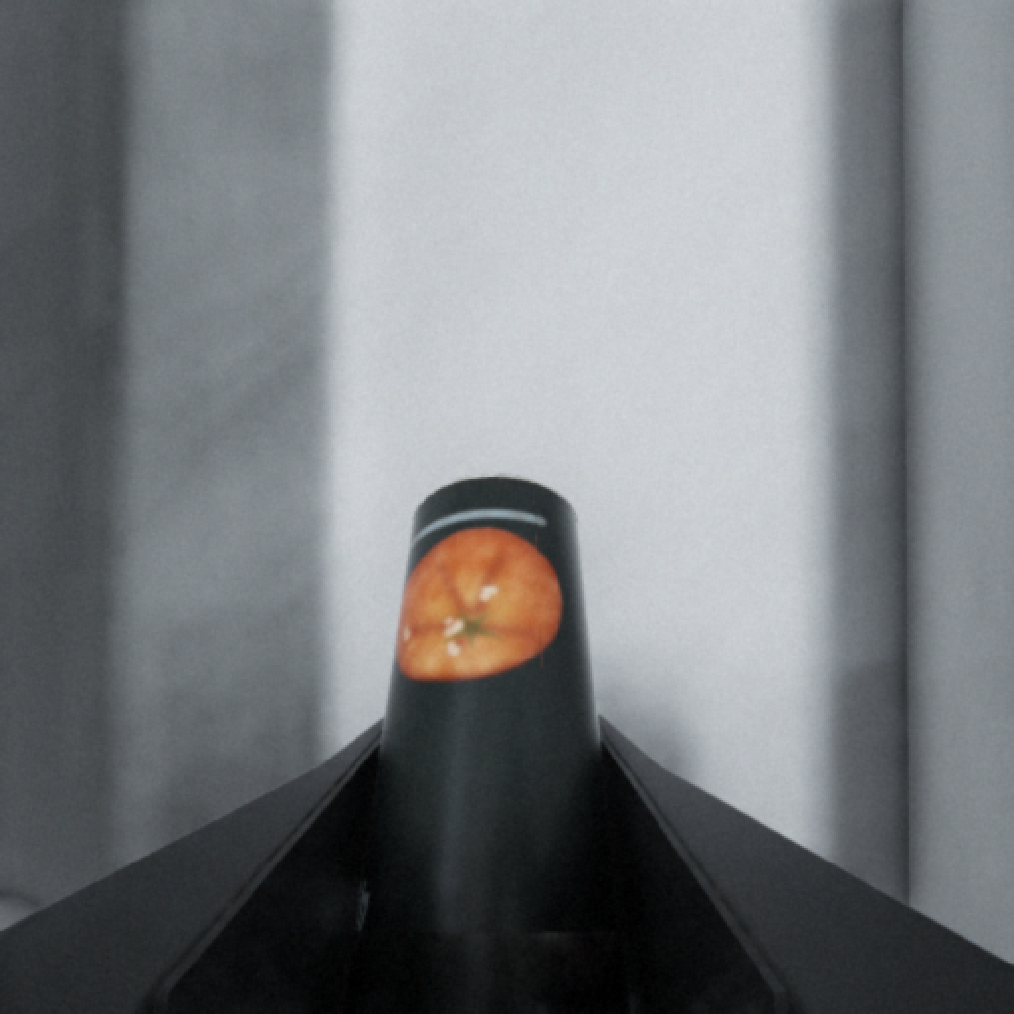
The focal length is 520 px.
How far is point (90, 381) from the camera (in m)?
0.273
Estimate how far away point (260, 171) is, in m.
0.237
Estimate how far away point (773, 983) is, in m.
0.040
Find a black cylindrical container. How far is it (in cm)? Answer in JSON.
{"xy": [472, 709], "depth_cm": 8.1}
